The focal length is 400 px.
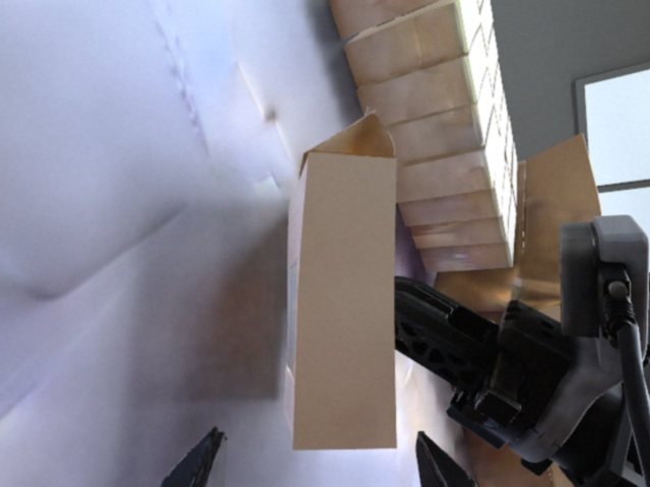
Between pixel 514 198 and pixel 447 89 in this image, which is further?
pixel 514 198

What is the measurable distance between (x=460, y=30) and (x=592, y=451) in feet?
0.863

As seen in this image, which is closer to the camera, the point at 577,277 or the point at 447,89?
the point at 577,277

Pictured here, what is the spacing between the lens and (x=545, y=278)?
41.7 centimetres

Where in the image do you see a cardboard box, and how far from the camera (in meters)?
[320, 405], 0.133 meters

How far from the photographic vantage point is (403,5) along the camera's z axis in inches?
11.41

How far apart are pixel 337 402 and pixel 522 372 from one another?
128mm

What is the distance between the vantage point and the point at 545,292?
402 mm

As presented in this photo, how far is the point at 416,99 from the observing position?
12.68 inches

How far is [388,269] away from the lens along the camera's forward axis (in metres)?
0.146

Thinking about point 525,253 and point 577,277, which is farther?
point 525,253

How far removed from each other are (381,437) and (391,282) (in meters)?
0.052

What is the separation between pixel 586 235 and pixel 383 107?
21.0cm

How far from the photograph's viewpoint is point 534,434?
0.176 meters

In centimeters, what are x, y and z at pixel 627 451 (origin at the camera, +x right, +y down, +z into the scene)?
(11.8, 8.1, 16.1)

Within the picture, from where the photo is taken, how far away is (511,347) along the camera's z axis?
183mm

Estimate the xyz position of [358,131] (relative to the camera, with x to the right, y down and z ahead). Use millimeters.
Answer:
(14, -46, 166)

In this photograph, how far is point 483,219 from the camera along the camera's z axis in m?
0.390
